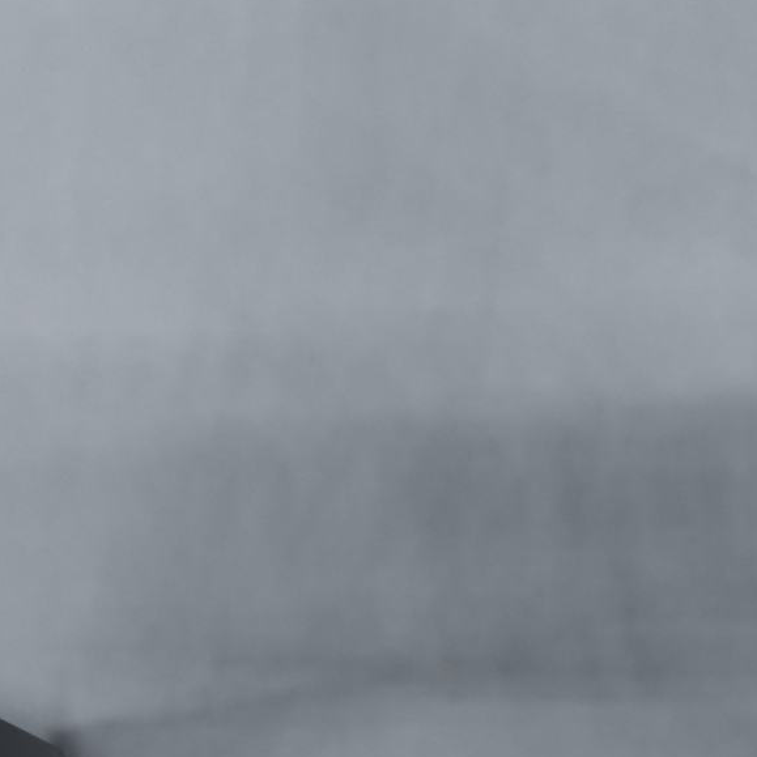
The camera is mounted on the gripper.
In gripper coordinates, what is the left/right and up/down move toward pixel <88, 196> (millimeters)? Move 33mm left and 40mm up.
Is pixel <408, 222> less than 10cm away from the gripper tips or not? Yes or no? yes
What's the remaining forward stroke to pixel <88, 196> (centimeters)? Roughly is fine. Roughly 2cm.
